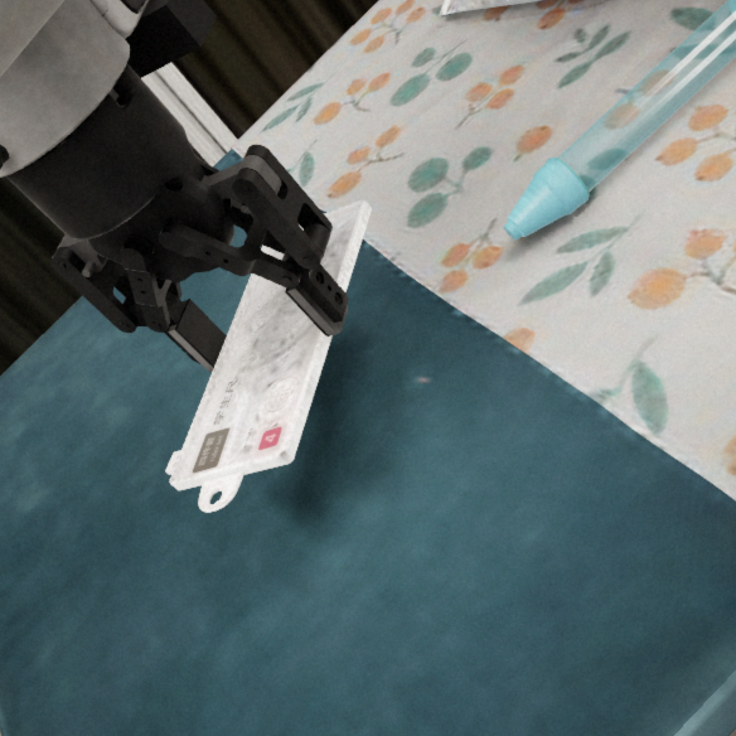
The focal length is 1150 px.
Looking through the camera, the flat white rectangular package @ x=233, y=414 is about 22.7 inches away.
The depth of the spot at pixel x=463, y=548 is 21.3 inches.
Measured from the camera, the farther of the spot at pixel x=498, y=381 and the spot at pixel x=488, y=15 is the spot at pixel x=488, y=15.
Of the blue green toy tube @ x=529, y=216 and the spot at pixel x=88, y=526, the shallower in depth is the blue green toy tube @ x=529, y=216.
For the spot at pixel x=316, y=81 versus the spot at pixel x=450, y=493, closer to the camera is the spot at pixel x=450, y=493.
